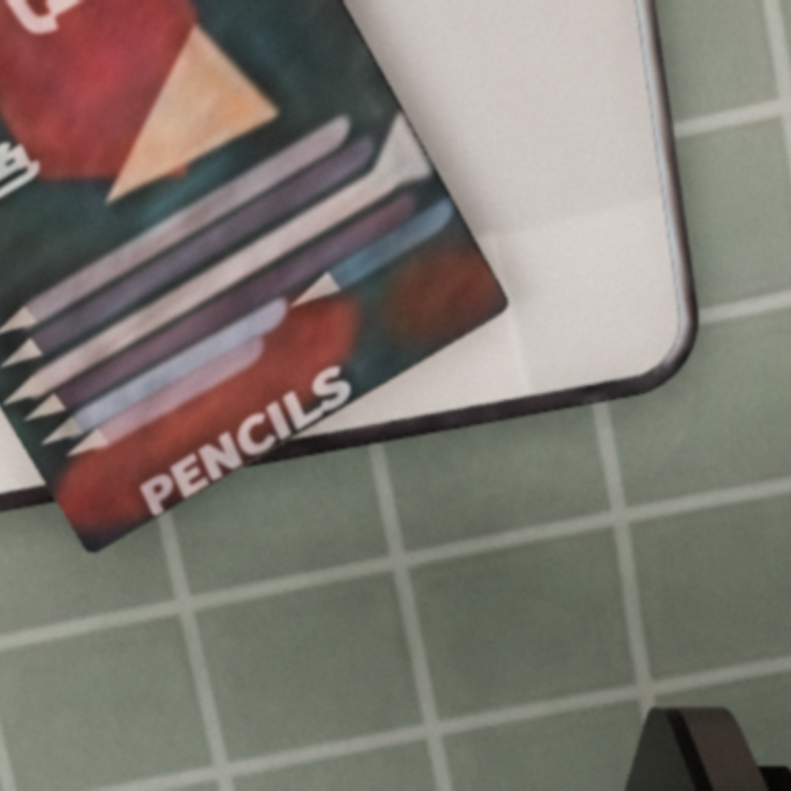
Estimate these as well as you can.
(1) Looking at the image, how far left or right of the fingertips is pixel (415, 223)?
Solution: right: 2.4 cm
(2) From the jaws, how far left or right is pixel (417, 188)?
Solution: right: 2.4 cm
(3) Along the gripper's forward direction, how far do the fingertips have left to pixel (417, 188)?
Solution: 10.0 cm
(4) Range to pixel (326, 334)?
Solution: 18.1 cm
(5) How far do I need to slide sideways to line up with pixel (326, 334)?
Solution: right: 0.8 cm
(6) Is pixel (415, 223) still farther away than 24 cm along the line the tool tip is pointing? True or false?
Solution: false
